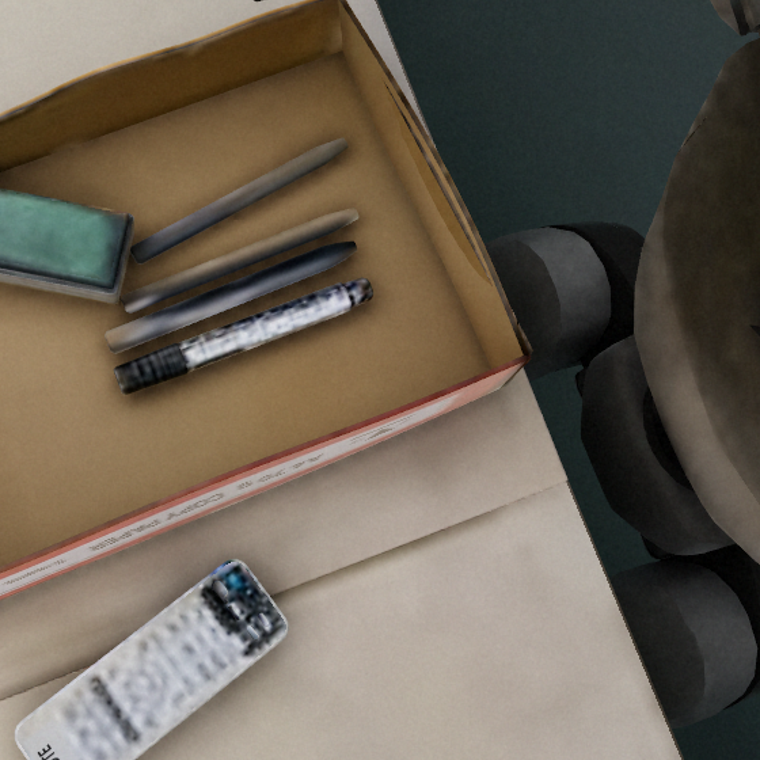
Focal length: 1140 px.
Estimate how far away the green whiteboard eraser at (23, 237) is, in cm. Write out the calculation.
Physical size: about 5.1 cm
Edge pixels: (14, 286), (32, 194)
Size in pixels = sqrt((32 - 14)^2 + (286 - 194)^2) = 94 px
Distance = focal length * physical size / size in pixels = 1140 * 5.1 / 94 = 61.9 cm
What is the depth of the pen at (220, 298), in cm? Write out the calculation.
Physical size: about 14.6 cm
Edge pixels: (107, 344), (355, 245)
Size in pixels = sqrt((355 - 107)^2 + (344 - 245)^2) = 267 px
Distance = focal length * physical size / size in pixels = 1140 * 14.6 / 267 = 62.3 cm
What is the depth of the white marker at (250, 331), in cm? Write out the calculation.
Physical size: about 10.9 cm
Edge pixels: (183, 357), (371, 287)
Size in pixels = sqrt((371 - 183)^2 + (357 - 287)^2) = 201 px
Distance = focal length * physical size / size in pixels = 1140 * 10.9 / 201 = 61.8 cm
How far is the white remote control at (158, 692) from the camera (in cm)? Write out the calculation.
Physical size: about 4.8 cm
Edge pixels: (120, 643), (181, 722)
Size in pixels = sqrt((181 - 120)^2 + (722 - 643)^2) = 100 px
Distance = focal length * physical size / size in pixels = 1140 * 4.8 / 100 = 54.7 cm
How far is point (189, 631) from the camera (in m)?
0.561
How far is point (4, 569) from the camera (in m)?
0.515
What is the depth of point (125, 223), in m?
0.603
